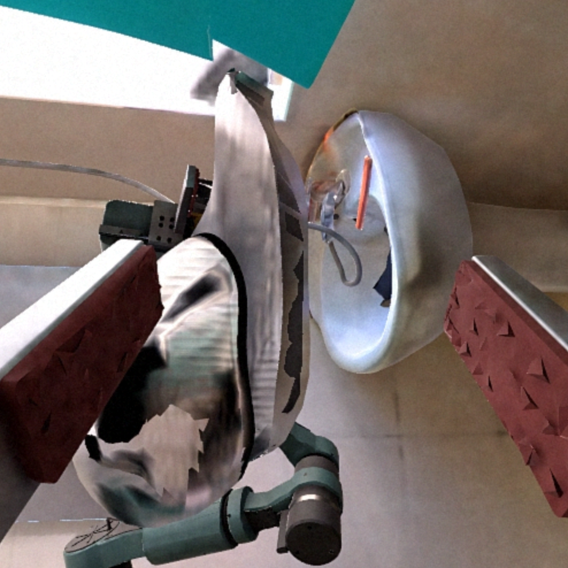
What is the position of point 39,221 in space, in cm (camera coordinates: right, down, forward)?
(-62.5, -16.1, 91.2)

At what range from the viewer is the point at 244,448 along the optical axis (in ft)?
0.531

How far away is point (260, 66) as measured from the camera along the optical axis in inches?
24.50

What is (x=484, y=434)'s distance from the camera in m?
0.961

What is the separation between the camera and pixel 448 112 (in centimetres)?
58.5

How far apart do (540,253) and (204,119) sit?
2.246ft

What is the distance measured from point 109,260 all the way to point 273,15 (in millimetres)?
307

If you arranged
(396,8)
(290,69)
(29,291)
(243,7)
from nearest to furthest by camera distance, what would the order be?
1. (243,7)
2. (290,69)
3. (396,8)
4. (29,291)

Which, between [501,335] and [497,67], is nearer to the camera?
[501,335]

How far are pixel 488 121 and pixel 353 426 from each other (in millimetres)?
728

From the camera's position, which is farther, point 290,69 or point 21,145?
point 21,145

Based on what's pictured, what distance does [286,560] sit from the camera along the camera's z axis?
0.841 meters

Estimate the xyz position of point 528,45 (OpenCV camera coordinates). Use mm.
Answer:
(313, -307, 453)

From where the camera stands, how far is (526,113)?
0.585m

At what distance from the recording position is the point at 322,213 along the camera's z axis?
29.17 inches

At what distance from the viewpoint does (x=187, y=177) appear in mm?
234

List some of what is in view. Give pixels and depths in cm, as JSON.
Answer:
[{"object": "orange handle", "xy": [367, 168], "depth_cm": 58.8}, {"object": "metallic tap", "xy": [338, 191], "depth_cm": 72.6}]

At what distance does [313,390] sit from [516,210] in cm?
60.9
